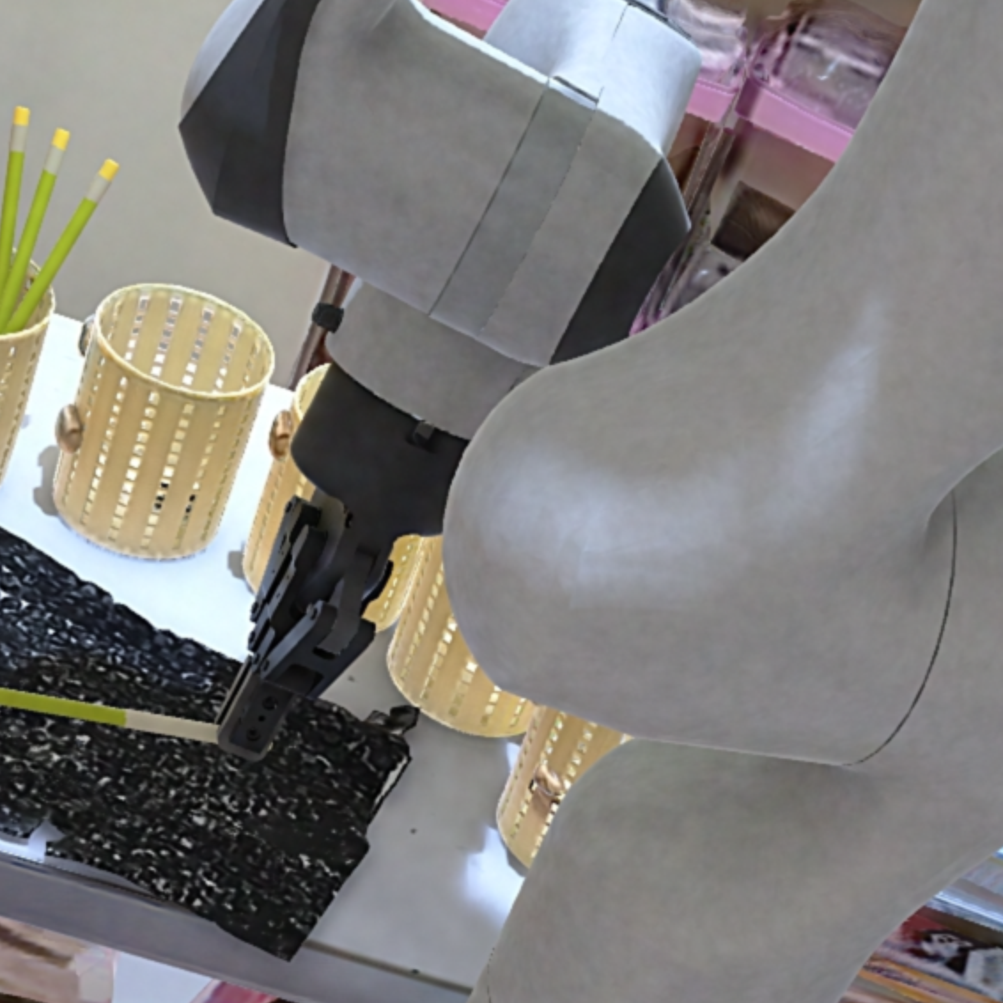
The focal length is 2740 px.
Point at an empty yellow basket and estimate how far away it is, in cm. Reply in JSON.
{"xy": [174, 424], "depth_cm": 123.4}
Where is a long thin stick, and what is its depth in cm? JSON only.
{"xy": [57, 704], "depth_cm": 114.2}
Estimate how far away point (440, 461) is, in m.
1.091
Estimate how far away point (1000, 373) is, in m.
0.709
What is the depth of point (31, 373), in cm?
124.1
